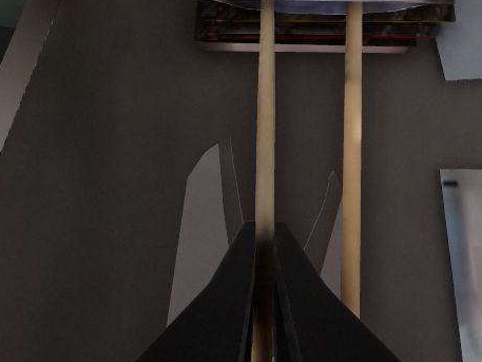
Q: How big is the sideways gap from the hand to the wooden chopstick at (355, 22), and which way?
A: 2.7 cm to the right or so.
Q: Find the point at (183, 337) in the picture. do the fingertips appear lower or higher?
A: The fingertips are higher in the picture.
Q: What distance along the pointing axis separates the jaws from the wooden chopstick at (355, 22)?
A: Close to 5.2 cm.
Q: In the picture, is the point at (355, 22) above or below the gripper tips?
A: In the picture, the point at (355, 22) is above the gripper tips.
